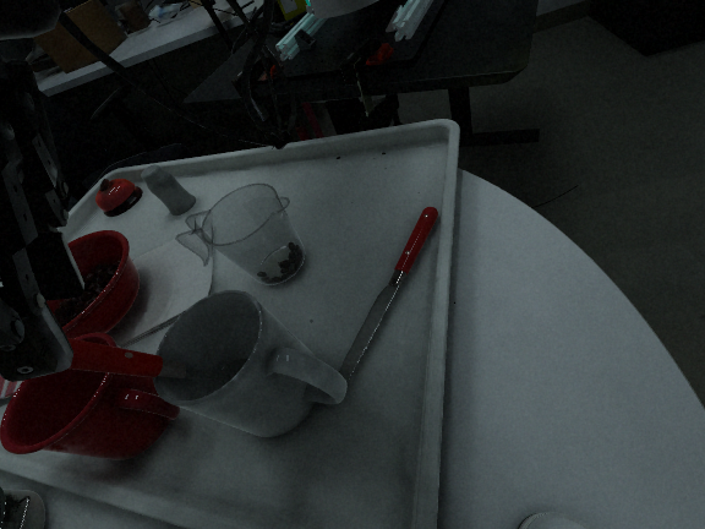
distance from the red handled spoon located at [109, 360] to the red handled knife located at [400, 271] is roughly 22.6 cm
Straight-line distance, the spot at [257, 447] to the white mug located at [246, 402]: 7.9 cm.
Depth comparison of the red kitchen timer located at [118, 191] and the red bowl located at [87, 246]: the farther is the red kitchen timer.
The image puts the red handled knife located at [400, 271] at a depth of 32.1 cm.
